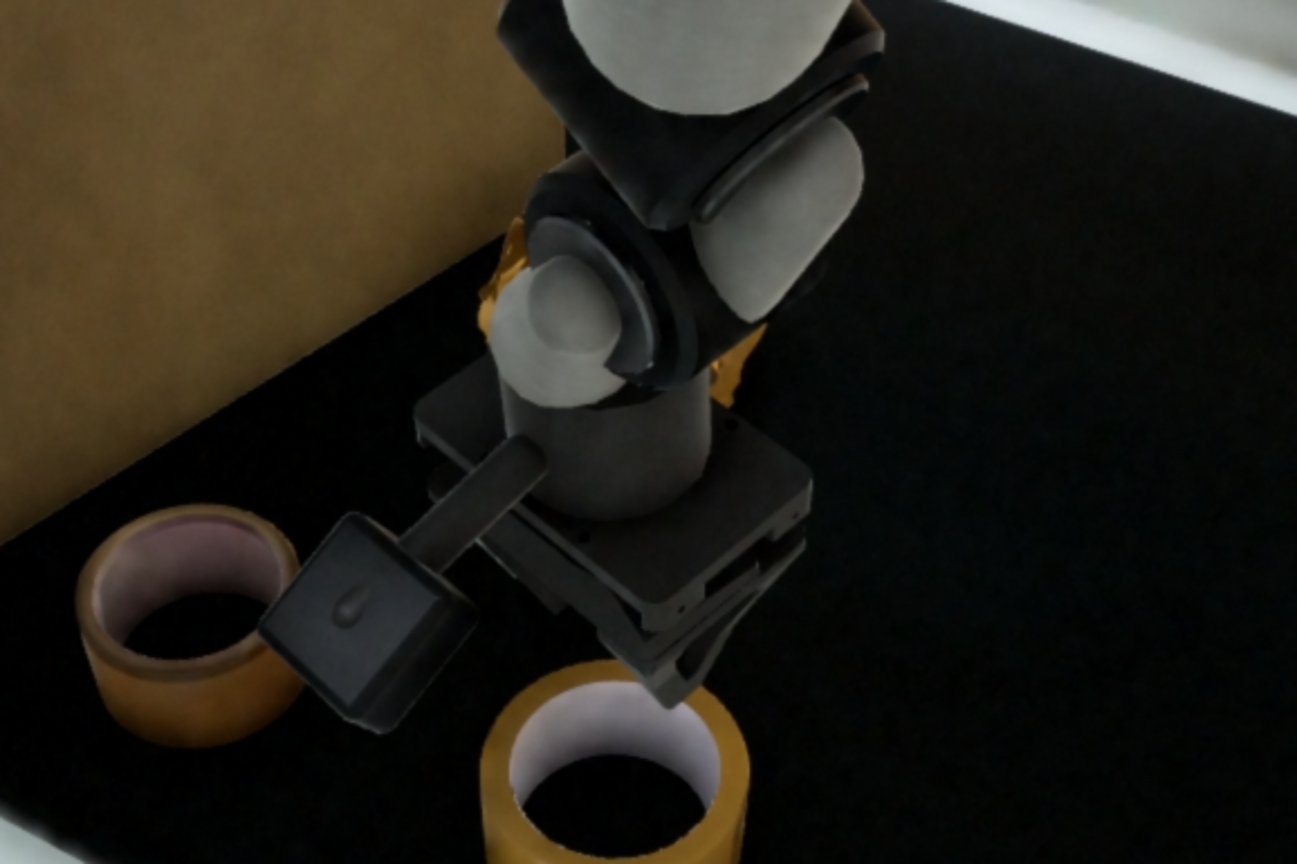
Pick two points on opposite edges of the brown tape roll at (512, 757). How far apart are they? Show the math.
True size ≈ 9.2 cm
Edge pixels: (483, 806), (747, 806)
Size in pixels = 747 - 483 = 264 px
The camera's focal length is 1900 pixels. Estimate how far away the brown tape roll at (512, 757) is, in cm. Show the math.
Depth = focal length · true size / size in pixels = 1900 · 9.2 / 264 = 66.2 cm
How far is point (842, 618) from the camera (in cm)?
78.1
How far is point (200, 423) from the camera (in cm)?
83.8
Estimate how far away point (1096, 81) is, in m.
1.041
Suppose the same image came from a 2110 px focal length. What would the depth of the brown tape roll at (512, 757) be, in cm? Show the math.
Depth = focal length · true size / size in pixels = 2110 · 9.2 / 264 = 73.5 cm
